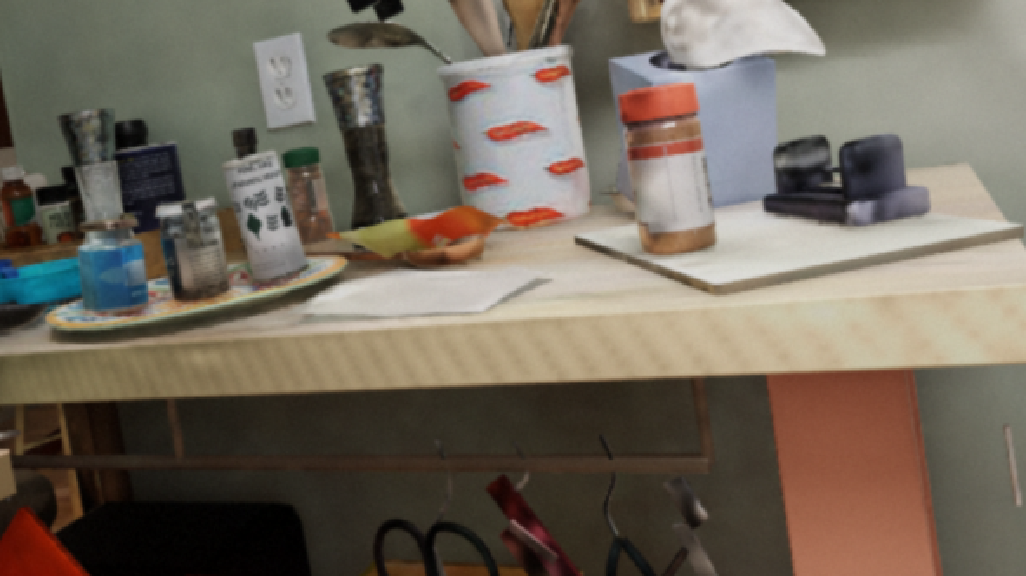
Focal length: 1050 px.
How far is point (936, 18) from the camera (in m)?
1.004
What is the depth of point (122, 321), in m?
0.809
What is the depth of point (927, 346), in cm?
55.6
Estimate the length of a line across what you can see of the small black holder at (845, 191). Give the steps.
True size ~ 5.6 cm
Edge pixels: (844, 144), (846, 225)
Apparent size = sqrt((846 - 844)**2 + (225 - 144)**2) = 81 px
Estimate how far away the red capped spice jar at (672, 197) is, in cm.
73.3
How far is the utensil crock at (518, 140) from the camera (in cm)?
104.4
